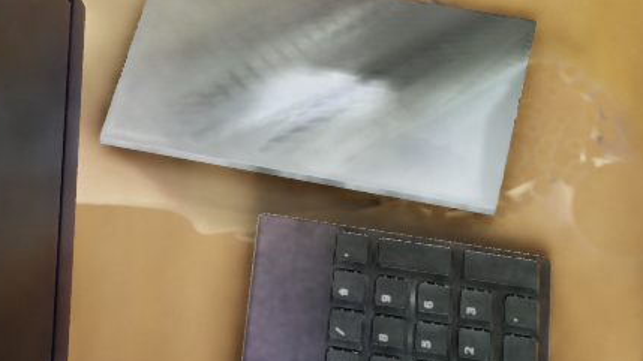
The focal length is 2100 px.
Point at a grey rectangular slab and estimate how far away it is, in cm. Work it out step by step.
Pixel: (364, 68)
Opposite edges: (130, 47), (515, 118)
Size in the image = sqrt((515 - 130)^2 + (118 - 47)^2) = 391 px
Real size: about 18.5 cm
Depth = focal length * real size / size in the image = 2100 * 18.5 / 391 = 99.4 cm
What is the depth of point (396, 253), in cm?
92.4
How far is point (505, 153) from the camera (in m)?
0.964
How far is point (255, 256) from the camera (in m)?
0.925
